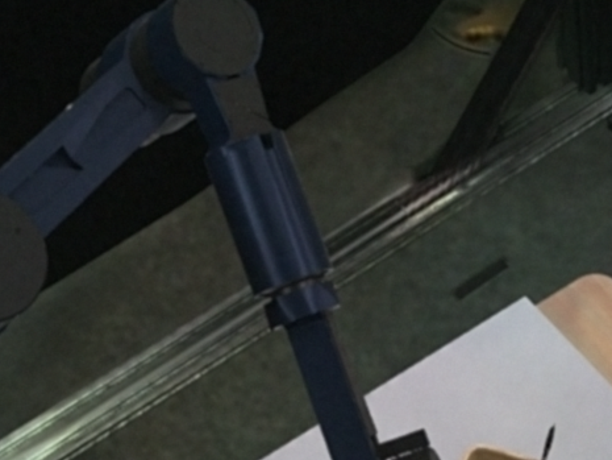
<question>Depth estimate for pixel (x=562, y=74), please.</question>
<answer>3.18 meters.</answer>
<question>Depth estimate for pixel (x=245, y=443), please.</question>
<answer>2.79 meters.</answer>
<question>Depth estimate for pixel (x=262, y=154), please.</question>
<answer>1.37 meters.</answer>
